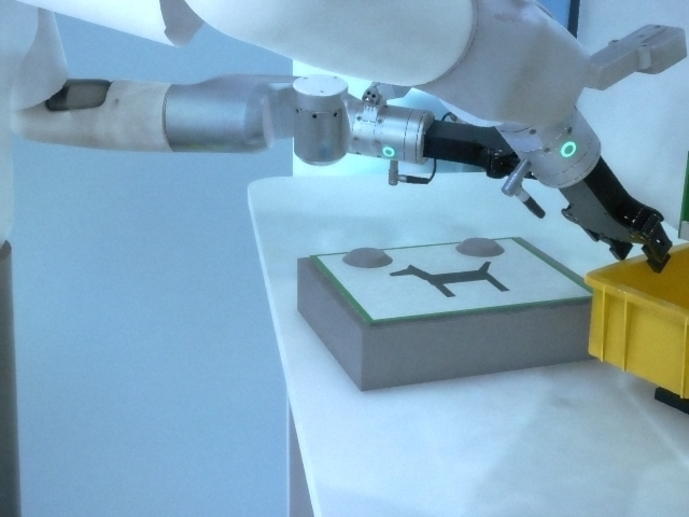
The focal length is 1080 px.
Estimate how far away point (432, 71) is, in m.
0.601
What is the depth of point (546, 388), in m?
0.926
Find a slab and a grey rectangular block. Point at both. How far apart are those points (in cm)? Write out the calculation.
Slab: pixel (376, 366), depth ≈ 90.8 cm
Grey rectangular block: pixel (408, 297), depth ≈ 95.6 cm
Difference in the image plane ≈ 6.4 cm
Depth difference = 95.6 − 90.8 = 4.8 cm
Distance = √(difference in the image plane² + depth difference²) = √(6.4² + 4.8²) = 8.0 cm
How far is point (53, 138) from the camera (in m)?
1.208
